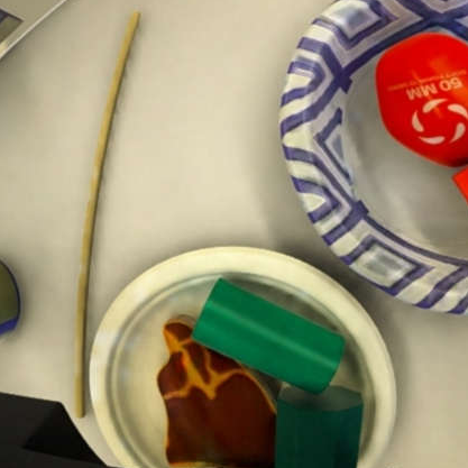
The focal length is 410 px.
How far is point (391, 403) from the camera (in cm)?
18.1
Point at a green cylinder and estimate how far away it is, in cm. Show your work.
Location: (321, 352)
Opposite edges: (203, 307), (336, 370)
Span in pixels = √((336 - 203)² + (370 - 307)²) = 147 px
Real span ≈ 5.9 cm
Distance = focal length × real span / span in pixels = 410 × 5.9 / 147 = 16.5 cm
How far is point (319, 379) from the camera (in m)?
0.163
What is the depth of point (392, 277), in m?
0.150
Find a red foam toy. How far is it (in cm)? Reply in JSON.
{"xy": [442, 112], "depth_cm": 13.0}
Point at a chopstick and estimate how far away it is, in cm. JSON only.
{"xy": [88, 248], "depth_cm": 18.1}
